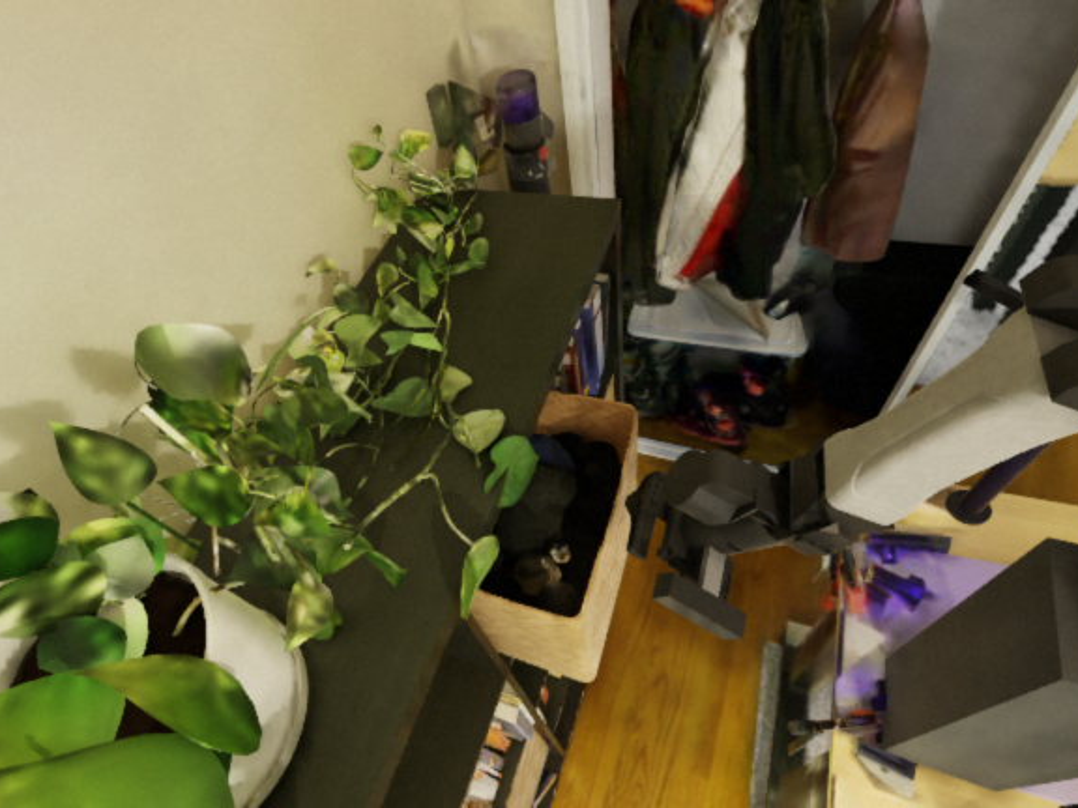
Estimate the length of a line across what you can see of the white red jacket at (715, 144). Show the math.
Real size ≈ 16.3 cm
Edge pixels: (685, 137), (754, 154)
Size in the image = sqrt((754 - 685)^2 + (154 - 137)^2) = 71 px
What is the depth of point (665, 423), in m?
2.44
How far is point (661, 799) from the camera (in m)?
1.72
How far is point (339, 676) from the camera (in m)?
0.66
